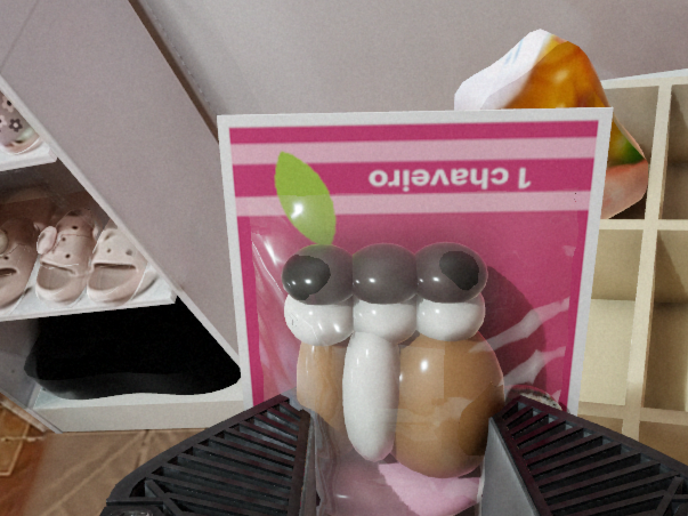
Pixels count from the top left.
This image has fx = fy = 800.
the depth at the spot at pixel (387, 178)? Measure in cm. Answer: 13.0 centimetres
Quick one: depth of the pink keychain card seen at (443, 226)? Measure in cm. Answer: 12.7 centimetres
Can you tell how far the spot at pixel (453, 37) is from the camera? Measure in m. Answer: 1.143 metres
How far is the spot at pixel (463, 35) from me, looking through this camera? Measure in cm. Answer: 114.0 centimetres
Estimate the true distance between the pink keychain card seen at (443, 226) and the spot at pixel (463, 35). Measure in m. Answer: 1.071 metres
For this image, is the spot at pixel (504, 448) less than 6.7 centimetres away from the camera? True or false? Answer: false
